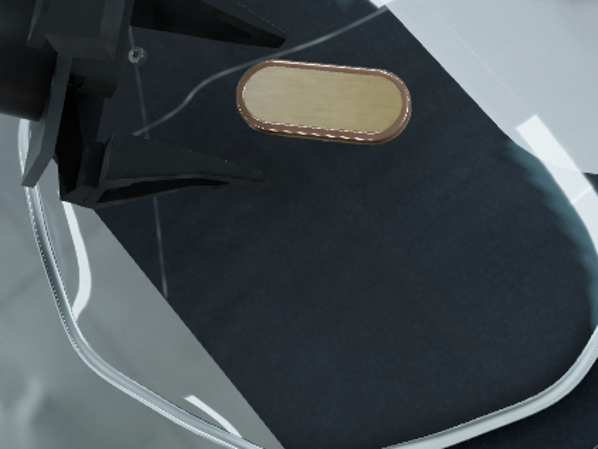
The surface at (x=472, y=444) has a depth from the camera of 0.77 m.
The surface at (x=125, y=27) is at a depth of 0.71 m.
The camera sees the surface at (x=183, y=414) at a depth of 0.78 m.
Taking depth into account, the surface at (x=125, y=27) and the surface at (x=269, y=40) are 0.08 m apart.
